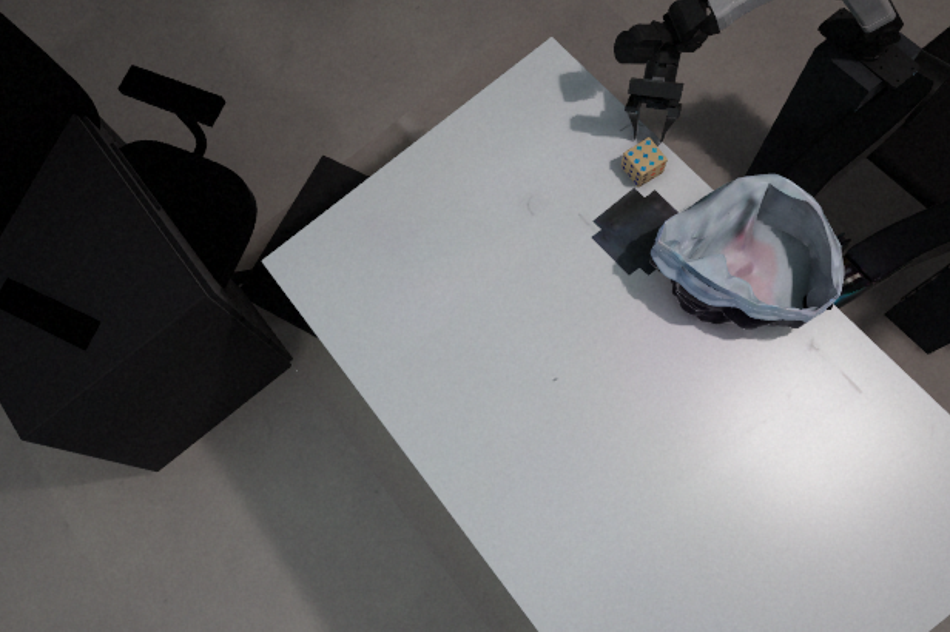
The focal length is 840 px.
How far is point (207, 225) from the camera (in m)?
2.08
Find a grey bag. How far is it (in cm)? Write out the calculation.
Location: (747, 259)
Edge pixels: (710, 192), (791, 328)
Apparent span = √((791 − 710)² + (328 − 192)²) = 158 px
Actual span ≈ 27.3 cm
Distance from the camera = focal length × actual span ÷ apparent span = 840 × 27.3 ÷ 158 = 145.1 cm
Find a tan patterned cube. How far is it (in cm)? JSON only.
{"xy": [636, 161], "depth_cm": 157.6}
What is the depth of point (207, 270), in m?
2.02
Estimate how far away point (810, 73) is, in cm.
179.1
